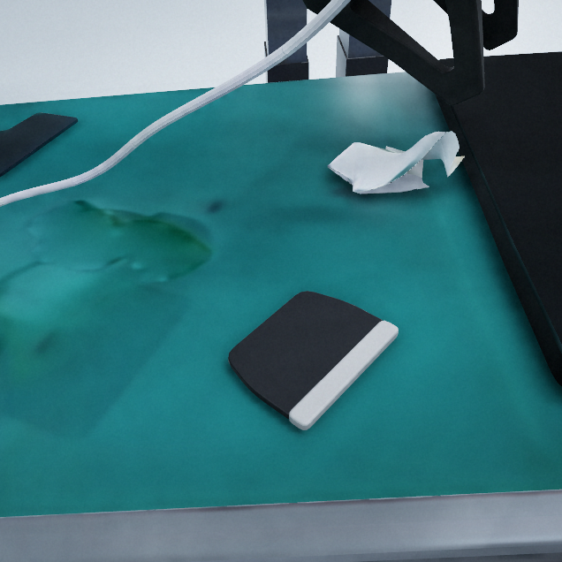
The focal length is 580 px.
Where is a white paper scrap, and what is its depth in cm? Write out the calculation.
Pixel: (373, 163)
Edges: (335, 173), (462, 156)
Apparent span = sqrt((462 - 335)^2 + (173 - 156)^2) = 128 px
Actual span ≈ 6.1 cm
Depth = focal length * actual span / apparent span = 580 * 6.1 / 128 = 27.6 cm
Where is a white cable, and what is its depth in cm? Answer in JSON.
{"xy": [297, 41], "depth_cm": 14.8}
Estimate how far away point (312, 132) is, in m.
0.33
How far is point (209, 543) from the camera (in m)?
0.16
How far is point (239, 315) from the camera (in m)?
0.23
